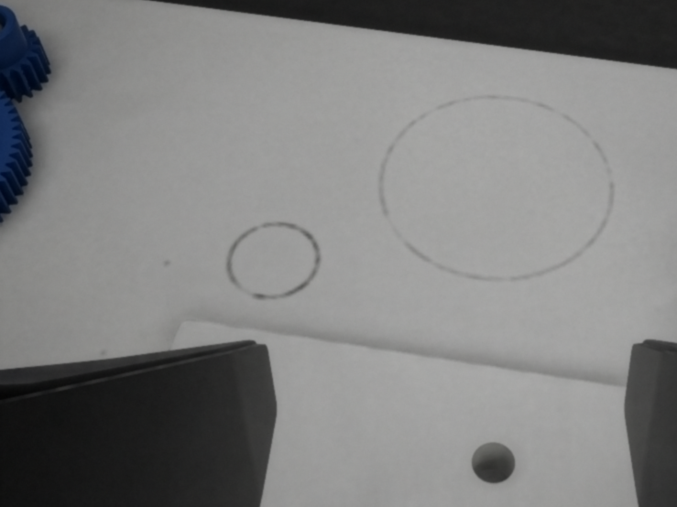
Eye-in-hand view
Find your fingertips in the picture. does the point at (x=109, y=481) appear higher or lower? Lower
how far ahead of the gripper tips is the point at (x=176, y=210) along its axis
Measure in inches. 5.2 in
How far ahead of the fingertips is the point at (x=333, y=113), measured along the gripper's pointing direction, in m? 0.165 m
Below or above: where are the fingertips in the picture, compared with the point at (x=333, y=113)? Below
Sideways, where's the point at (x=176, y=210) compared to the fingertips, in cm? Left 7.3 cm
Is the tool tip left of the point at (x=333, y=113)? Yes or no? No
